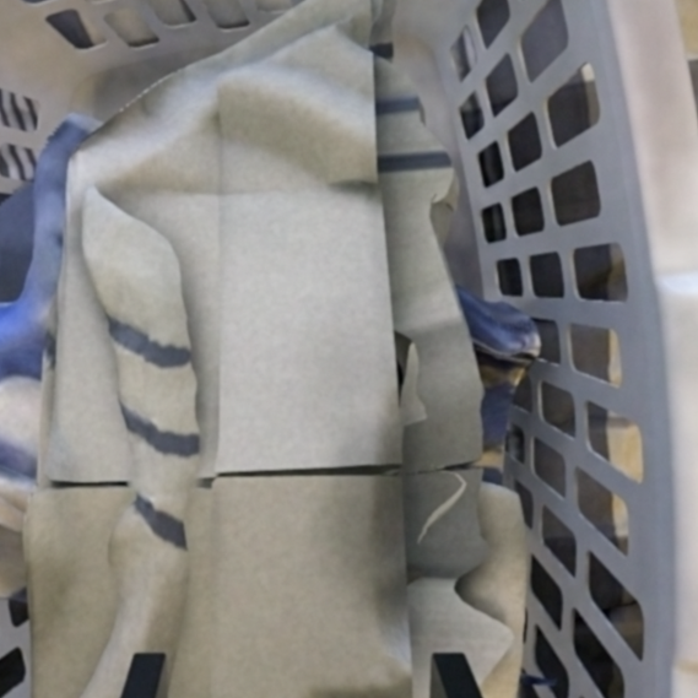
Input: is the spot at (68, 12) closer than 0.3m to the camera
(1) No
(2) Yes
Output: (1)
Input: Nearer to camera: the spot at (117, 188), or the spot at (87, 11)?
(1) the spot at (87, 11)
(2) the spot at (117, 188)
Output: (2)
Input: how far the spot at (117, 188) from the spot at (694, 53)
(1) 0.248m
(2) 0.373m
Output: (2)
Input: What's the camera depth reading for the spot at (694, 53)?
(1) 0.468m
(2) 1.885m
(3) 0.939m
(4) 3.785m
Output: (1)
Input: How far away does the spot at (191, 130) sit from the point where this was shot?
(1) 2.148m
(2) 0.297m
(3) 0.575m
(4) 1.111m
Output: (2)
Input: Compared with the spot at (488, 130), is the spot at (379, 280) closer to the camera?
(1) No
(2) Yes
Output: (2)
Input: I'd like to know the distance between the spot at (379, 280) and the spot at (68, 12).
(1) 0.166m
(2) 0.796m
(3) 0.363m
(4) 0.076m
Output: (3)
